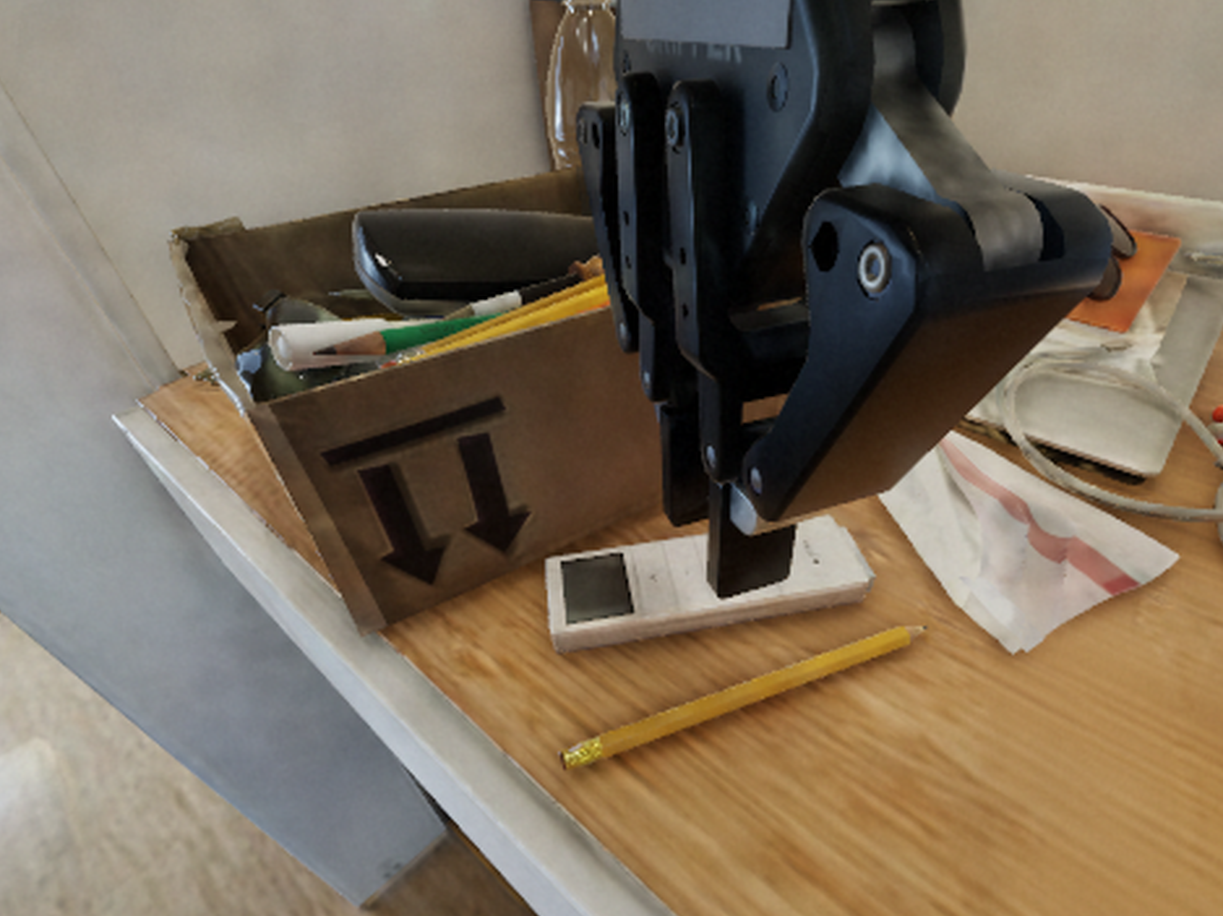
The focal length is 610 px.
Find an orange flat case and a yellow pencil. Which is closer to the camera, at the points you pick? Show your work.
Orange flat case: pixel (1143, 272), depth ~ 42.8 cm
Yellow pencil: pixel (705, 708), depth ~ 21.2 cm
Compare the depths: 21.2 < 42.8
Closer to the camera: yellow pencil
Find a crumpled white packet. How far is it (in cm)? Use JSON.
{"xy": [981, 520], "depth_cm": 27.3}
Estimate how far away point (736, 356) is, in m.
0.110
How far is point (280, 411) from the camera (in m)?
0.179
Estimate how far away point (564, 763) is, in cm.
20.0
